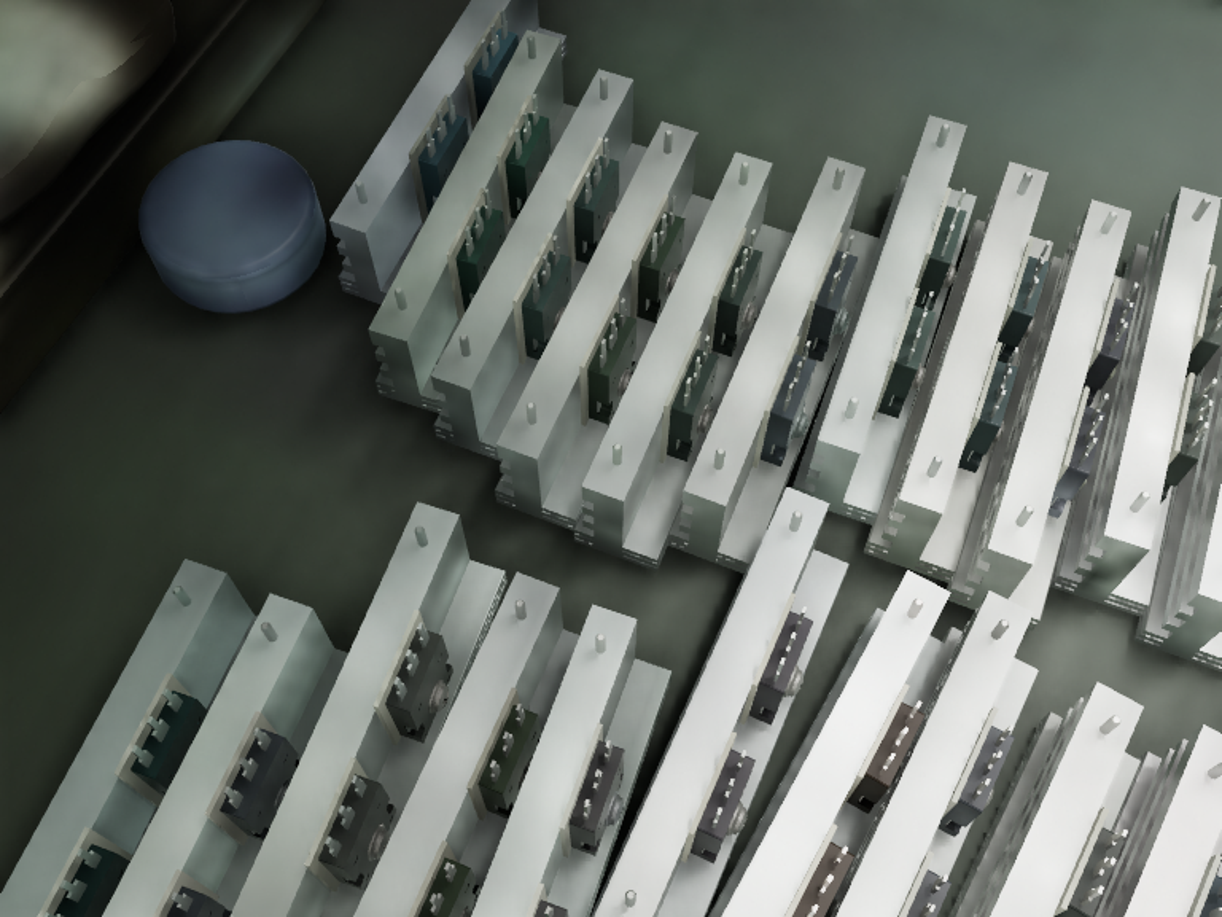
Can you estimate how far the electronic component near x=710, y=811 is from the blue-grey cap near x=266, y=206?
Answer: about 17 centimeters
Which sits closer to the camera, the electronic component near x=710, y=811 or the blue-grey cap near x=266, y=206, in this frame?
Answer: the electronic component
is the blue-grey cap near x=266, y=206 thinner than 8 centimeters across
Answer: yes
